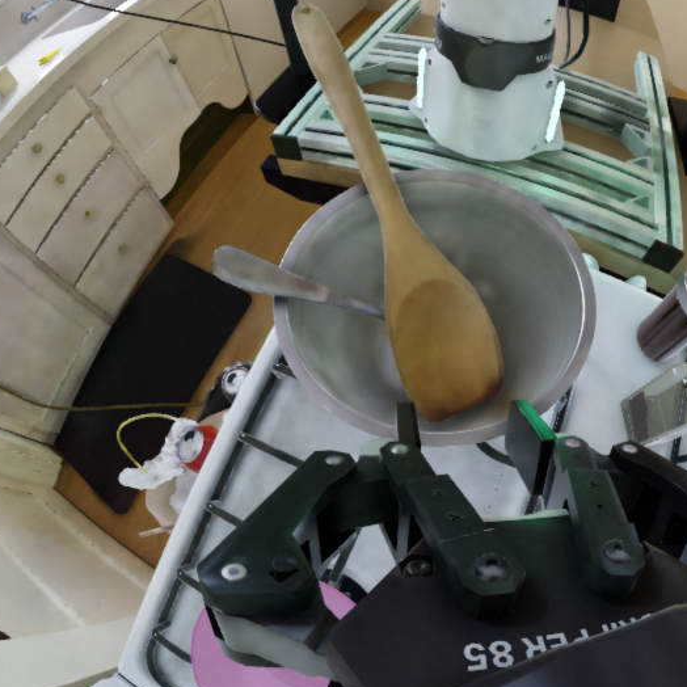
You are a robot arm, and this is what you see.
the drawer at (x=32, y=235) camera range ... 105.6 centimeters
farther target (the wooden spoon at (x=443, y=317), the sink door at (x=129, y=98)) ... the sink door
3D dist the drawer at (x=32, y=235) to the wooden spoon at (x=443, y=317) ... 133.9 centimeters
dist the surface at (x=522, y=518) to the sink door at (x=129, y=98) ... 164.9 centimeters
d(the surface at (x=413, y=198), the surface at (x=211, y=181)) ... 179.7 centimeters
